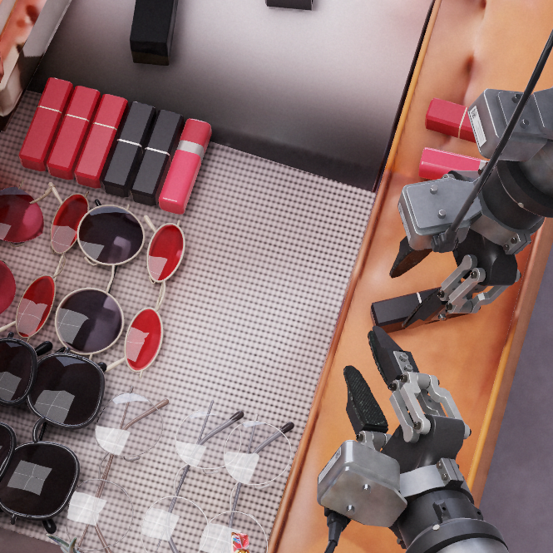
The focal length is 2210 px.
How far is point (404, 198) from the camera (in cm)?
153.4
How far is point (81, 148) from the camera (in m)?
1.75
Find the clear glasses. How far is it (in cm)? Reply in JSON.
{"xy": [132, 422], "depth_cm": 165.3}
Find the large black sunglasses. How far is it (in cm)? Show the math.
Pixel: (71, 407)
Opposite edges: (27, 519), (78, 355)
Span in the image = √((78 - 27)² + (519 - 355)²) = 172 px
Real span ≈ 13.3 cm
Distance from the camera = focal length · real span / span in the image = 2210 · 13.3 / 172 = 170.9 cm
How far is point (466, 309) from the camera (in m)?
1.60
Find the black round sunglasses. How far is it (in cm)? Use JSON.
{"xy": [120, 229], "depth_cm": 172.3}
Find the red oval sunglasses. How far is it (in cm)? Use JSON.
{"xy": [169, 247], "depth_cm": 171.6}
